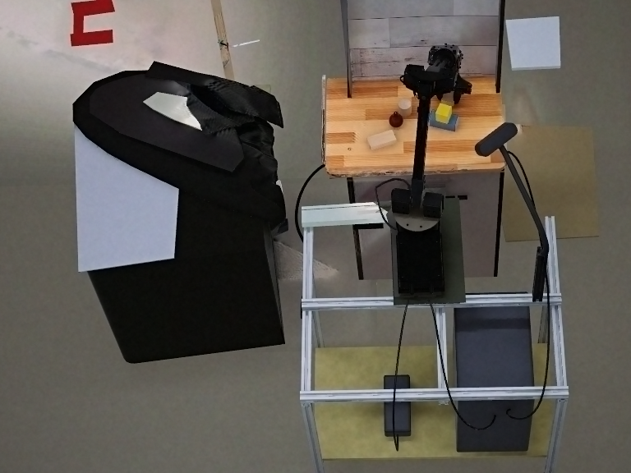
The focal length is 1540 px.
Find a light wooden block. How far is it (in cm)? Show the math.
Position in the image: (384, 136)
Edge pixels: (368, 144), (395, 136)
Span in pixels = sqrt((395 - 368)^2 + (144 - 136)^2) = 28 px
Real span: about 6.3 cm
Distance = focal length * real span / span in pixels = 1540 * 6.3 / 28 = 346.5 cm
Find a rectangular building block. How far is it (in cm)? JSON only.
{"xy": [444, 126], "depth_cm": 342.5}
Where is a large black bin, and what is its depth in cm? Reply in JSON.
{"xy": [203, 289], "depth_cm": 350.9}
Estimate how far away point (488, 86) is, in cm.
348.5
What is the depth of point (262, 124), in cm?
348.4
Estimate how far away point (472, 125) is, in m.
3.437
